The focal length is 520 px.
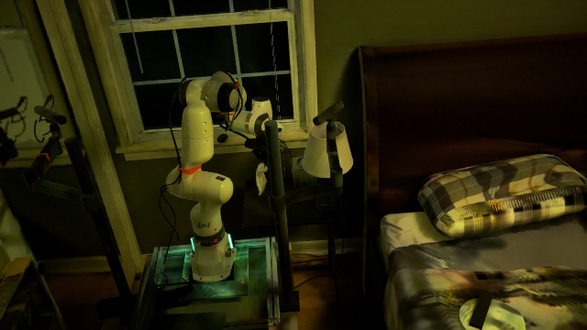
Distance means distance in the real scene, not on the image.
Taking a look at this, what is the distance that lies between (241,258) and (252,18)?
1.07 metres

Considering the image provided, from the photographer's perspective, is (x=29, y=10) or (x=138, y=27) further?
(x=138, y=27)

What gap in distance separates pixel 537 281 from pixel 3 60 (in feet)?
6.90

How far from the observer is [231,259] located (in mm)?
2020

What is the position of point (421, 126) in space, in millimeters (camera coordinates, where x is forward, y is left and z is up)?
(2369, -583, 173)

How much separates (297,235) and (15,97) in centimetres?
170.1

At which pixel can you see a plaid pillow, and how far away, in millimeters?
[527,197], 2143 millimeters

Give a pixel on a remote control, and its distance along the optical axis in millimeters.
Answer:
[481,306], 1875 millimeters

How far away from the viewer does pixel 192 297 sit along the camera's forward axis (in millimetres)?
1901

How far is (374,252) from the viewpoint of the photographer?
246.3cm

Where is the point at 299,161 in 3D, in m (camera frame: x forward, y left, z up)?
(2.561, -0.029, 0.016)

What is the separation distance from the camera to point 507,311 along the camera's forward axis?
1873 mm

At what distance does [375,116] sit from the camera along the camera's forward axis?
7.653 ft

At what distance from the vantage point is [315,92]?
8.244ft

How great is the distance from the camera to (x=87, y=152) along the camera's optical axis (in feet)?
8.07

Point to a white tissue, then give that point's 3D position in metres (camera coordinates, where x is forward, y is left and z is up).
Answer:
(260,167), at (2.441, 0.153, -0.011)

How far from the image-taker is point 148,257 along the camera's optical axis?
2169 mm

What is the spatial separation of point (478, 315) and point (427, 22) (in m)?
1.29

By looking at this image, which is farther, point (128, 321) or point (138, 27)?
point (138, 27)

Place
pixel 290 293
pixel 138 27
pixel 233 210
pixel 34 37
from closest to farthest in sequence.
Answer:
pixel 290 293 < pixel 34 37 < pixel 138 27 < pixel 233 210
